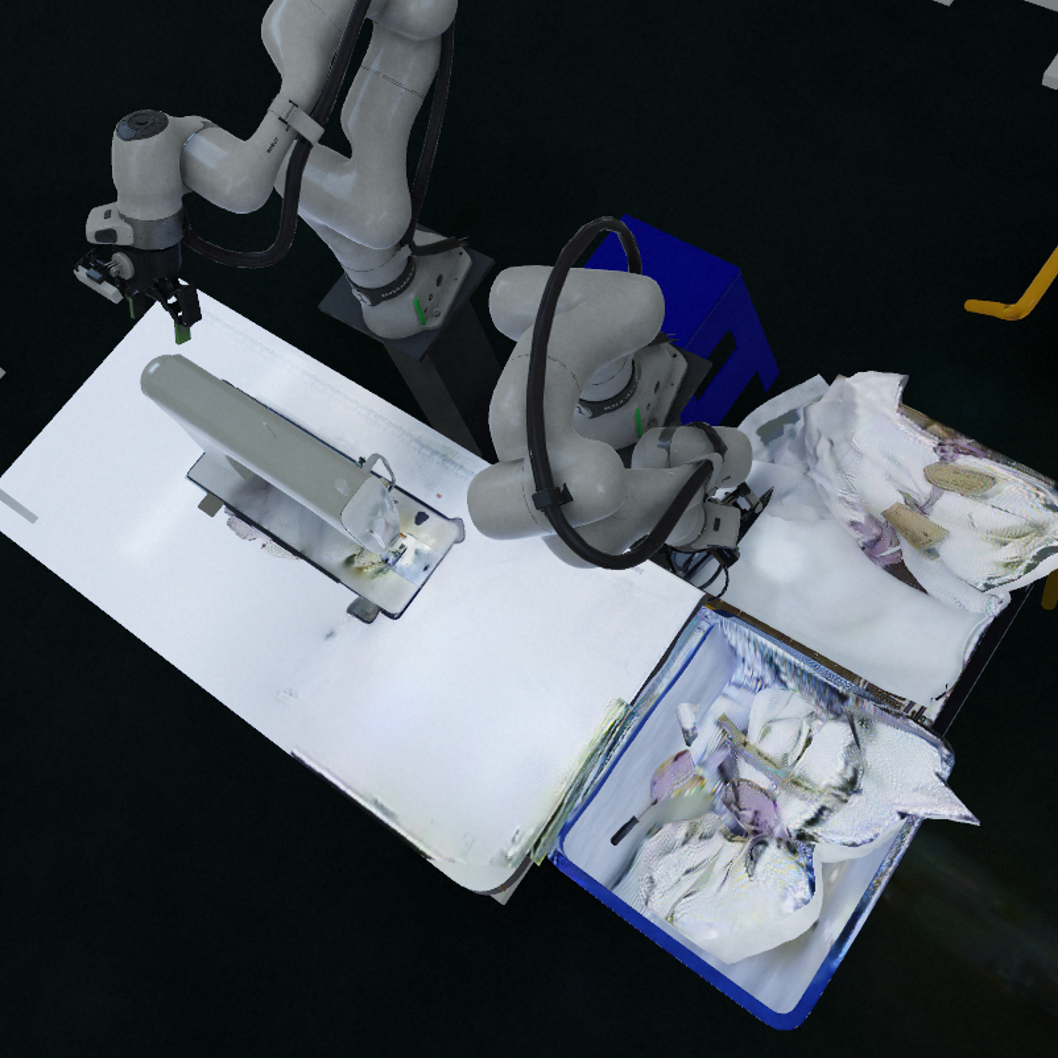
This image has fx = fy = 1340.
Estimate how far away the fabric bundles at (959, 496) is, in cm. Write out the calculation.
Real size ≈ 44.7 cm
Edge pixels: (841, 409), (1057, 568)
Apparent size = √((1057 - 841)² + (568 - 409)²) = 268 px
Depth = focal length × real size / apparent size = 1340 × 44.7 / 268 = 223.5 cm
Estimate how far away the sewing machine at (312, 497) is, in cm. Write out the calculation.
Real size ≈ 49.4 cm
Edge pixels: (148, 384), (403, 560)
Apparent size = √((403 - 148)² + (560 - 384)²) = 310 px
Depth = focal length × real size / apparent size = 1340 × 49.4 / 310 = 213.5 cm
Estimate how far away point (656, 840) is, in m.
2.001
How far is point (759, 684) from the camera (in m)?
2.073
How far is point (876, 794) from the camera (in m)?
1.886
